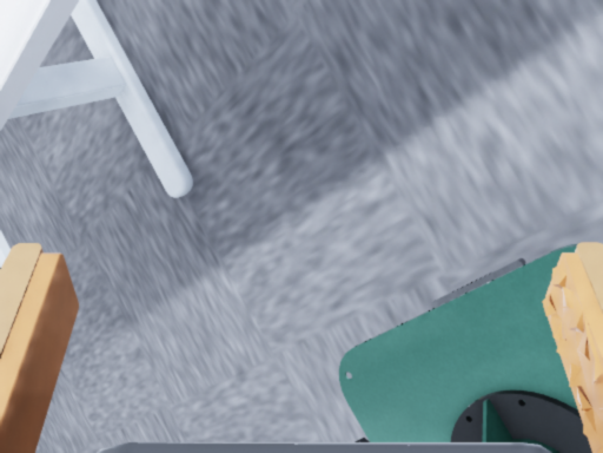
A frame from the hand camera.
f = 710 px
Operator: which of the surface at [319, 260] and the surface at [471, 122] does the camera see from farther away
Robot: The surface at [319, 260], it's more distant.
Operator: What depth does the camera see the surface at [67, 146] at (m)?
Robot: Depth: 1.89 m.
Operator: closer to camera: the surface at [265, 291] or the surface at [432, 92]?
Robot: I'd say the surface at [432, 92].
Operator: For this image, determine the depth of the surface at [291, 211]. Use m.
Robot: The surface at [291, 211] sits about 1.40 m away.
